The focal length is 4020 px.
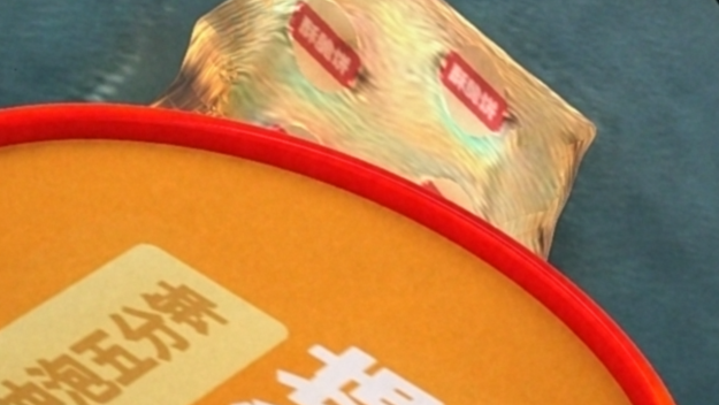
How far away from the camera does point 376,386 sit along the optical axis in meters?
0.518

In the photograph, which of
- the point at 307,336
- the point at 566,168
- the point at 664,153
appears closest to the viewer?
the point at 307,336

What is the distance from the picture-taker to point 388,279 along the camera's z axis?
21.26 inches

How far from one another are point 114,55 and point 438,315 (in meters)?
0.268

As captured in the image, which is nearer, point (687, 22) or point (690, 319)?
point (690, 319)

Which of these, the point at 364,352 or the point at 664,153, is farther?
the point at 664,153

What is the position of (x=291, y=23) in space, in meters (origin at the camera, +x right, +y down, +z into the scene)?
(-0.012, -0.032, 0.722)

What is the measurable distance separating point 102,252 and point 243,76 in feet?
0.551

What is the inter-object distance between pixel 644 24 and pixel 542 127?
0.363ft

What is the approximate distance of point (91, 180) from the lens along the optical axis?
0.538 meters

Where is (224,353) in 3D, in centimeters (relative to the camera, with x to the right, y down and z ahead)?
(-1.7, 1.9, 51.3)

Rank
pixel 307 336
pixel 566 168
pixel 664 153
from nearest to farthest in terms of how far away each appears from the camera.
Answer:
pixel 307 336
pixel 566 168
pixel 664 153

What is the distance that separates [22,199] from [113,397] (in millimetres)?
42

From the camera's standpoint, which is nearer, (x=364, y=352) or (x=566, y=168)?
(x=364, y=352)

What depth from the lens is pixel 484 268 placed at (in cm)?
55.0

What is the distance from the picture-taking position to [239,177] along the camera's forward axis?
550 millimetres

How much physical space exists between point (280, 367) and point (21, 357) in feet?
0.116

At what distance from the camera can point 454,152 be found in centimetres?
72.3

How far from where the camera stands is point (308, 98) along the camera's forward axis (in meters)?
0.701

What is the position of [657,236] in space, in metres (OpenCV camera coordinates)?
(0.059, 0.007, 0.801)

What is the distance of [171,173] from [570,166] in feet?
0.802

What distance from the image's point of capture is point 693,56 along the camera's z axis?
0.870 m

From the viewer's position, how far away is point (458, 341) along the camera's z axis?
20.97 inches
